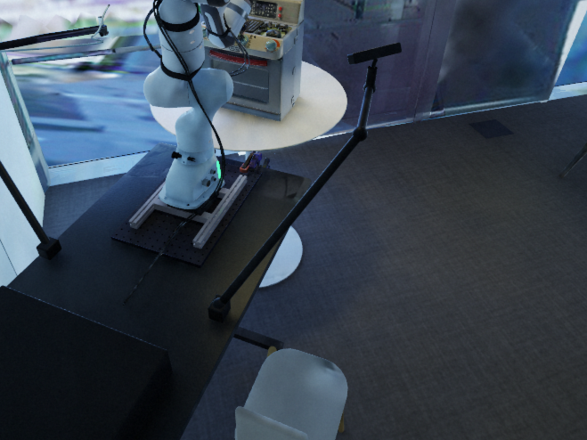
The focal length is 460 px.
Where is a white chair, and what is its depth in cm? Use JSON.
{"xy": [313, 396], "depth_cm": 164.9}
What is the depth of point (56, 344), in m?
1.01
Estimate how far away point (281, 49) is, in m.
1.78
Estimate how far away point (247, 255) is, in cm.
133.5
